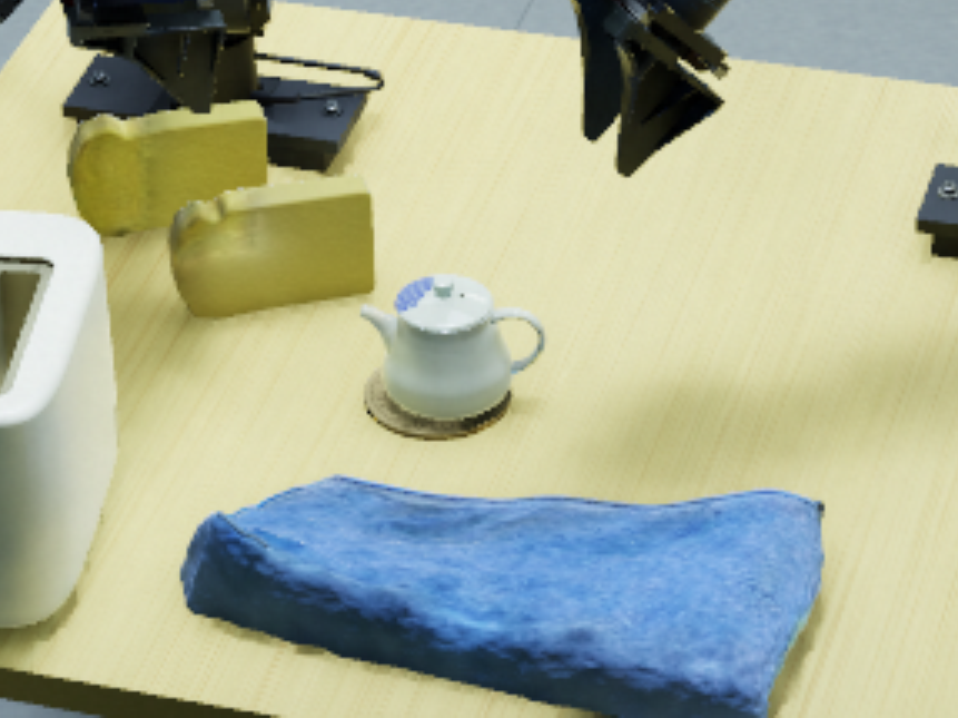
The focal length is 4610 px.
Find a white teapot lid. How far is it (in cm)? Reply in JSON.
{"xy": [422, 305], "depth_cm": 297.4}
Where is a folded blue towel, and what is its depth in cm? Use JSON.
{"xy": [482, 572], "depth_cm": 279.7}
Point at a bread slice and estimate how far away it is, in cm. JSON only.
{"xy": [225, 248], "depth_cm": 308.5}
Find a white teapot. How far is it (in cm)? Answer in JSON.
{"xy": [425, 365], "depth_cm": 296.8}
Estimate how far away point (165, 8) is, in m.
3.030
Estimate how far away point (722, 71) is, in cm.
286.3
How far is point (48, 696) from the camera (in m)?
2.797
